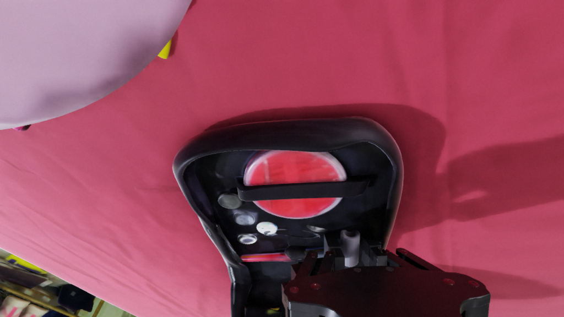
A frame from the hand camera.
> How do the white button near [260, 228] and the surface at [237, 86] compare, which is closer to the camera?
The surface at [237, 86]
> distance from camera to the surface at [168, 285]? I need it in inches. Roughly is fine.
About 11 in
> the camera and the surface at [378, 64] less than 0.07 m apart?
No
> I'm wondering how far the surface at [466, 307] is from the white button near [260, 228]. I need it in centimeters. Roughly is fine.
About 12 cm
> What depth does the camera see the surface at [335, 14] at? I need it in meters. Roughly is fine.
About 0.10 m
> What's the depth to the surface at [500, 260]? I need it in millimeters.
About 211 mm
